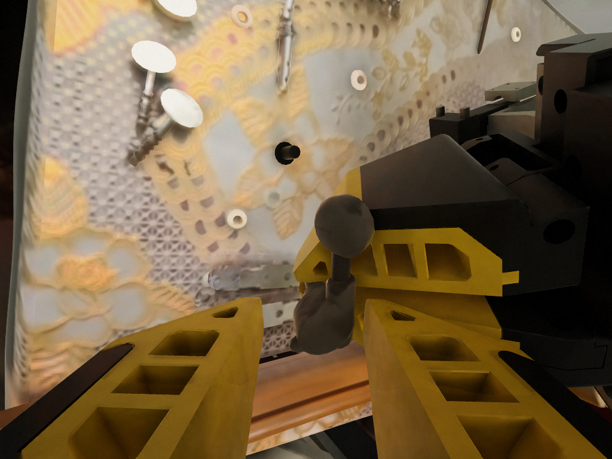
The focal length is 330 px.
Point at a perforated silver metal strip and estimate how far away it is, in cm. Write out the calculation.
Location: (275, 274)
Endpoints: (253, 264), (254, 289)
Apparent size = sqrt((254 - 253)^2 + (289 - 264)^2) = 25 px
True size: about 1.5 cm
Depth = focal length * true size / apparent size = 330 * 1.5 / 25 = 19.8 cm
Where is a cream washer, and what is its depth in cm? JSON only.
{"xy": [248, 14], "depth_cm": 17.8}
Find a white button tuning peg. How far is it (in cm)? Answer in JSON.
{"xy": [182, 106], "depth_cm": 16.3}
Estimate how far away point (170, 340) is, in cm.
7.0
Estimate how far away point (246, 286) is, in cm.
19.3
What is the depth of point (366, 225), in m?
0.07
